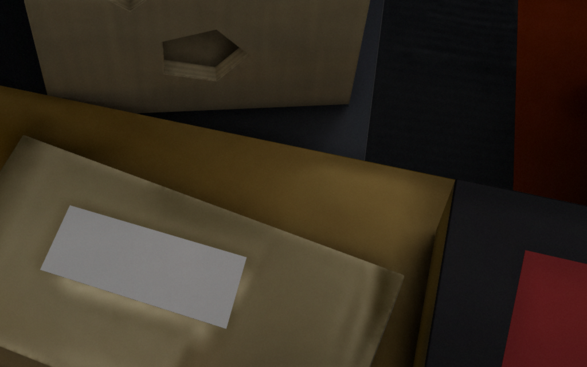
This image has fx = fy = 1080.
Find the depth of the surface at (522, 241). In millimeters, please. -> 412 mm
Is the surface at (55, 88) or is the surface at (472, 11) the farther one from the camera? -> the surface at (472, 11)
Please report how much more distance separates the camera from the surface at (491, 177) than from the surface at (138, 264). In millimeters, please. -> 952 mm
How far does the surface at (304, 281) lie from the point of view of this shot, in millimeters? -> 405 mm
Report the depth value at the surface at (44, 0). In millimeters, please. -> 426 mm
